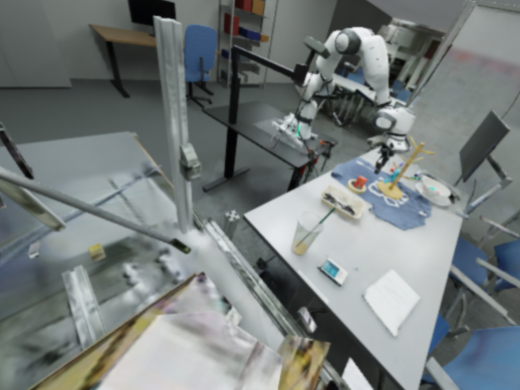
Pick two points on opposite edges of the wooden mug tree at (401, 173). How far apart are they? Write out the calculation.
Real span: about 35.6 cm
Edges: (386, 195), (423, 143)
Apparent span = sqrt((423 - 386)^2 + (195 - 143)^2) = 64 px
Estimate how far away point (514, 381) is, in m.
0.633
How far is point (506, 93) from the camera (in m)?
1.667
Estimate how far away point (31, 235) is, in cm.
63.0
